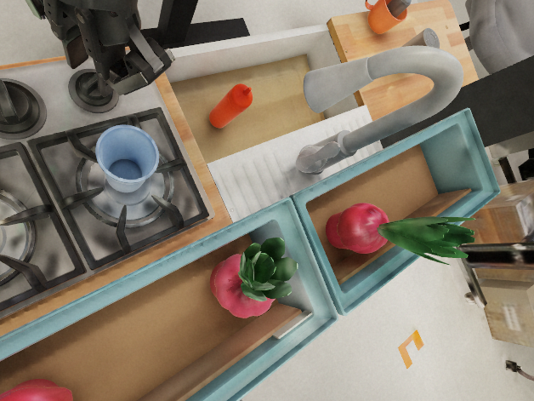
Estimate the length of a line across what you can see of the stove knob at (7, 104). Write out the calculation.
Physical size ≈ 5.0 cm
Edge pixels: (1, 131), (13, 82)
Size in pixels = √((13 − 1)² + (131 − 82)²) = 50 px
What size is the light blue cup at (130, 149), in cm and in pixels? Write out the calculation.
Physical size ≈ 5.1 cm
Edge pixels: (105, 176), (147, 133)
Size in pixels = √((147 − 105)² + (176 − 133)²) = 60 px
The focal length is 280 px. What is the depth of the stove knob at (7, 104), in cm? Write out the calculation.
Distance = focal length × physical size ÷ size in pixels = 280 × 5.0 ÷ 50 = 28.0 cm
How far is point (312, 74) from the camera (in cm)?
25.9
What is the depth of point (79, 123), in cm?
29.2
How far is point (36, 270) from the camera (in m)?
0.256
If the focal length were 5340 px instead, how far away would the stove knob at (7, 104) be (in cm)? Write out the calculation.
Distance = focal length × physical size ÷ size in pixels = 5340 × 5.0 ÷ 50 = 534.0 cm
